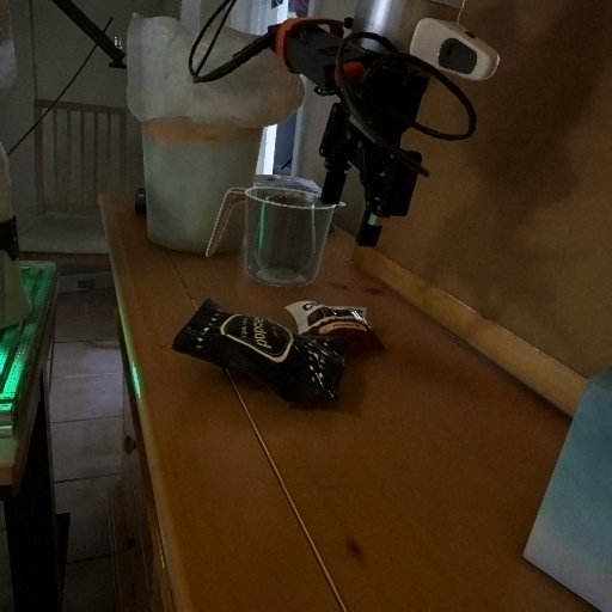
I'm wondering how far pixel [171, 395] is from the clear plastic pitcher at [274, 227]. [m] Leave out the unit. 0.320
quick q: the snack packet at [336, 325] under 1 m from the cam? yes
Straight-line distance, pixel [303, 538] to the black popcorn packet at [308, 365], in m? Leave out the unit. 0.184
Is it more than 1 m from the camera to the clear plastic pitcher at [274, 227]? no
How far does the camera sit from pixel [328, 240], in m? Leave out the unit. 1.080
